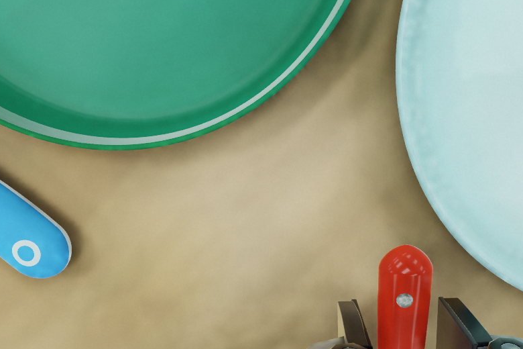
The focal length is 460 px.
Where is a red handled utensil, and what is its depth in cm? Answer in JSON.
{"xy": [410, 281], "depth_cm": 14.6}
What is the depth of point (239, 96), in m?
0.171
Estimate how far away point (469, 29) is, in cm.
16.7
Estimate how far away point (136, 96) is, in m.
0.174
